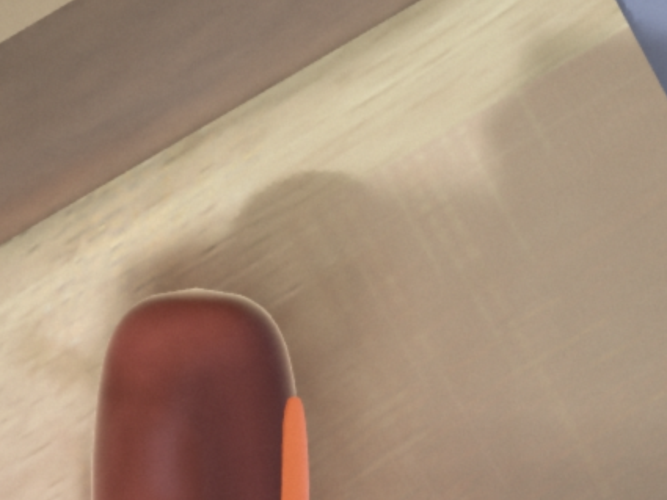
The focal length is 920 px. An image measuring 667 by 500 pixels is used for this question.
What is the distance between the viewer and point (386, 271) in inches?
6.60

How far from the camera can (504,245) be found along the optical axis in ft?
0.561

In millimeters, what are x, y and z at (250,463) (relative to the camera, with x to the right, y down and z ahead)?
(-10, 27, 114)

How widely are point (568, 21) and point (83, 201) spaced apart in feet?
0.299

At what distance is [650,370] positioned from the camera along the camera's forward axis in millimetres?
175

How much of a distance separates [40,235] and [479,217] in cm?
7.8

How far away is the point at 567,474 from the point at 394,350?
0.128ft

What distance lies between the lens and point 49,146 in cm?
9.9

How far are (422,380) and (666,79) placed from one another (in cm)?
7.1

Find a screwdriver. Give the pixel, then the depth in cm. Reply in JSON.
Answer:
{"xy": [217, 375], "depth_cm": 11.3}

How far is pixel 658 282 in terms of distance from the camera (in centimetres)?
17.6

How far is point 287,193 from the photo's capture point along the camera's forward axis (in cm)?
16.5

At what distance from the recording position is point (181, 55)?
0.312 ft

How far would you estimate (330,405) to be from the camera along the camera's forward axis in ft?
0.544

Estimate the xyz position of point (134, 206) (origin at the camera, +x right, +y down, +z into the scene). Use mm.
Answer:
(-35, -8, 160)
